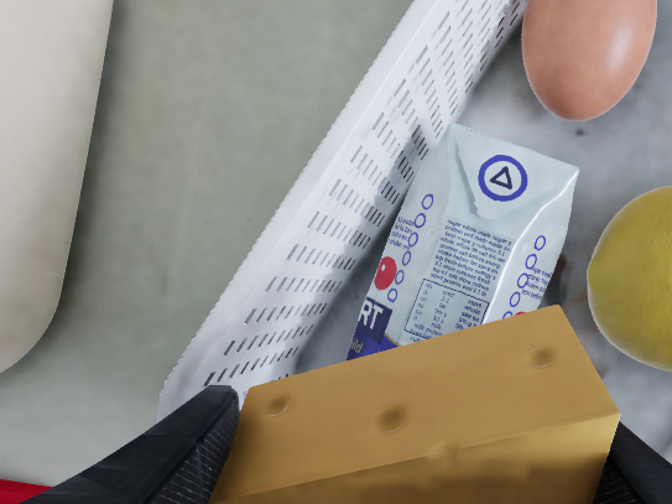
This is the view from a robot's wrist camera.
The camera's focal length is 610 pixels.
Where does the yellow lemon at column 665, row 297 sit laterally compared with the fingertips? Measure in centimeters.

7.1 centimeters right

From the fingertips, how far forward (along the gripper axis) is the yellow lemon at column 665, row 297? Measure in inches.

2.0 inches

